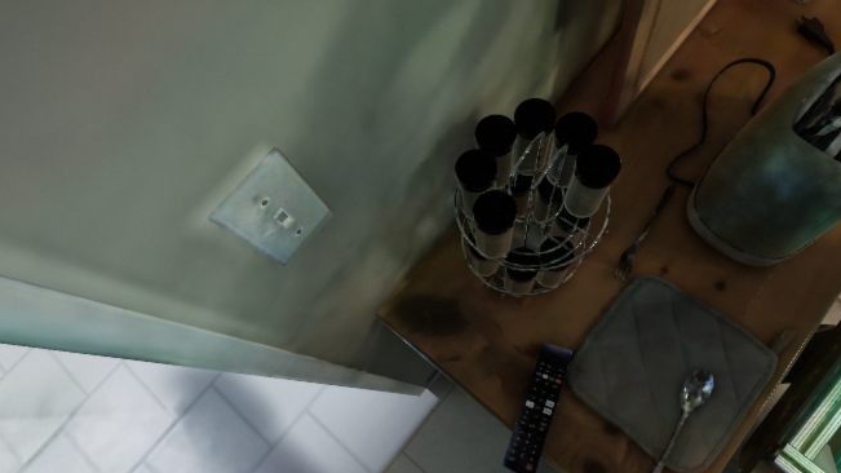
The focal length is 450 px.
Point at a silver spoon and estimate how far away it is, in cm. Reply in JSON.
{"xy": [695, 388], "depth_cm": 59.2}
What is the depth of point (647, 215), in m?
0.68
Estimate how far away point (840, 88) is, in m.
0.48
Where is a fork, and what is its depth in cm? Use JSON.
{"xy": [628, 253], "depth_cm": 66.2}
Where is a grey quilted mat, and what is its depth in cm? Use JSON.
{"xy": [638, 365], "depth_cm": 61.0}
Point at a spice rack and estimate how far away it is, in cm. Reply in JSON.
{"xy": [535, 235], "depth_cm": 68.4}
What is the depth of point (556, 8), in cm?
52.8
